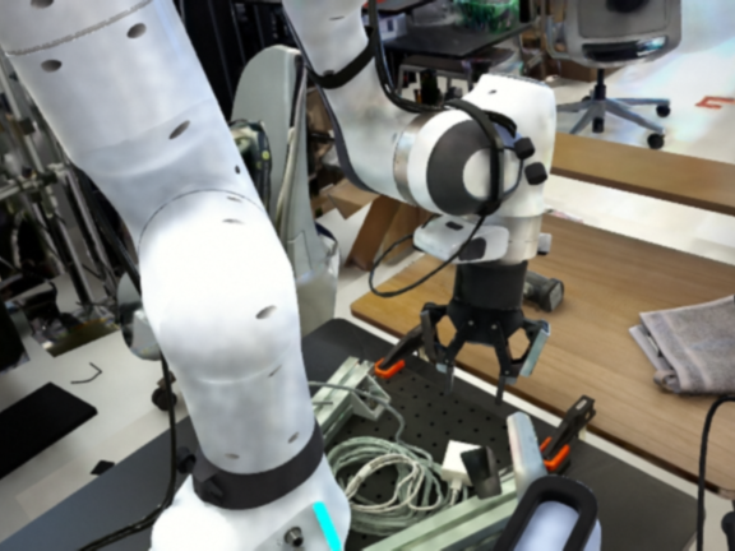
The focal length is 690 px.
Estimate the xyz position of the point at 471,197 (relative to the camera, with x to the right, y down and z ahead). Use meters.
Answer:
(0.092, -0.070, 0.619)

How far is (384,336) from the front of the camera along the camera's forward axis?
7.425 feet

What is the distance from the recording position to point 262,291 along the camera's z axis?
1.477 feet

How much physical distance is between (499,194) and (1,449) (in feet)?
6.223

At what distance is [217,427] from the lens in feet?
1.915

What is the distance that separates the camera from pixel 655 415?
0.879 metres

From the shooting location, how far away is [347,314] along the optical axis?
2.394 metres

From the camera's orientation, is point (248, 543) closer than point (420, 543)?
Yes

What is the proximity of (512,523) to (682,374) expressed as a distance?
389mm

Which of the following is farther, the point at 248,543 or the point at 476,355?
the point at 476,355

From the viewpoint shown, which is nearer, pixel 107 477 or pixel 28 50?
pixel 28 50

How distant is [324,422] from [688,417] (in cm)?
45.2

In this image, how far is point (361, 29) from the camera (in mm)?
638

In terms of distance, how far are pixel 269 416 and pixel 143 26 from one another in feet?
1.053

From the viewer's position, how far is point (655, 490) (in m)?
0.779

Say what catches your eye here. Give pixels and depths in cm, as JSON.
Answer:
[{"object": "coiled gray cable", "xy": [374, 517], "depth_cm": 76.6}]

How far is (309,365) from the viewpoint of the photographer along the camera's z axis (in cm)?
104.2

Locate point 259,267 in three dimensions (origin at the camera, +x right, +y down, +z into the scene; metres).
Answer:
(-0.071, -0.005, 0.455)
